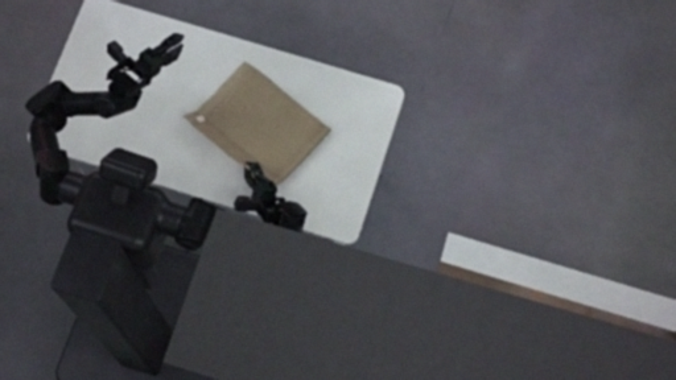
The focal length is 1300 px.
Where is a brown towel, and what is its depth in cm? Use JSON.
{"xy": [276, 119], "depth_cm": 449.5}
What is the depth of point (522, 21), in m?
5.493
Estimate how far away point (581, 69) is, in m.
5.419
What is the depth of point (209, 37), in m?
4.605
